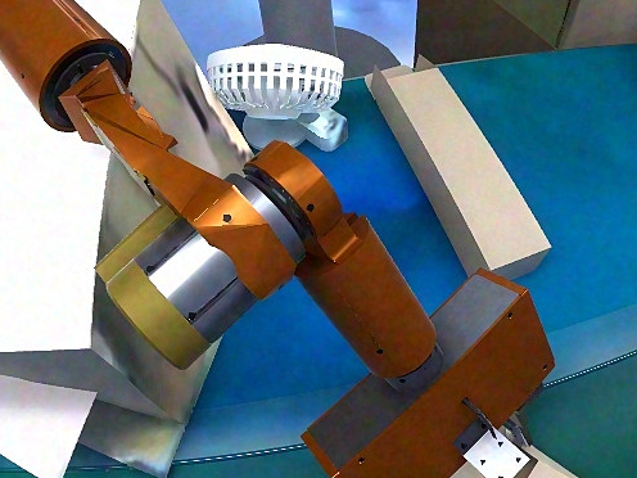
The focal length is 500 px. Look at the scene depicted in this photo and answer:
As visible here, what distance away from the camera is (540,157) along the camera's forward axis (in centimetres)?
53.8

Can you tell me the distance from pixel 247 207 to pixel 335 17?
199.8 centimetres

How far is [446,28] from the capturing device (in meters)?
0.98

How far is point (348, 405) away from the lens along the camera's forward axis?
287mm

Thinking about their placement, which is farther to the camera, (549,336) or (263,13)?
(263,13)

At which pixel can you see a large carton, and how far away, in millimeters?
(39, 410), 344 millimeters

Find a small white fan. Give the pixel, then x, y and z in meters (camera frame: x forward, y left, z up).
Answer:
[271, 106], at (0.483, 0.046, 0.131)

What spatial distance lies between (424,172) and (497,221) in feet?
0.34

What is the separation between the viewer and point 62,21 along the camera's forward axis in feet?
0.73

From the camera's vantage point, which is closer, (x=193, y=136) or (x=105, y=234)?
(x=105, y=234)

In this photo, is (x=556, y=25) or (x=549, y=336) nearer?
(x=549, y=336)

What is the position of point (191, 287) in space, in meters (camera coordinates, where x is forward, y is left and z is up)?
(0.182, 0.047, -0.018)

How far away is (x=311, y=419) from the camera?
41.9cm

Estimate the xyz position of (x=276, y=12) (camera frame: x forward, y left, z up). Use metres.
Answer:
(0.996, 0.090, 0.482)

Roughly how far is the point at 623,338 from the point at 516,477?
171 mm

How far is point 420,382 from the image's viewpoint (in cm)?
26.5

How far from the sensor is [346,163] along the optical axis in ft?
1.82

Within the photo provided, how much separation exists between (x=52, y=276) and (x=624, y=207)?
1.804 ft

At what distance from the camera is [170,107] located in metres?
0.40
